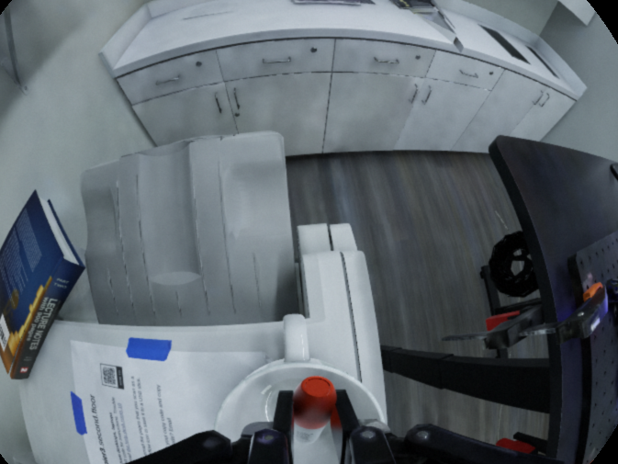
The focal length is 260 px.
The camera sees the cabinet door at (511, 109) at a depth of 109.9 cm.
Relative to the camera, the drawer at (362, 50) is deeper than the spot at (44, 262) by 61.6 cm.
The direct distance between the thick blue hardback textbook at (31, 299) and the cabinet door at (511, 109) works out to 203.3 cm.
From the lens, the spot at (491, 151) is about 21.3 cm away.
Relative to the camera, the spot at (394, 294) sits at a depth of 124.0 cm.
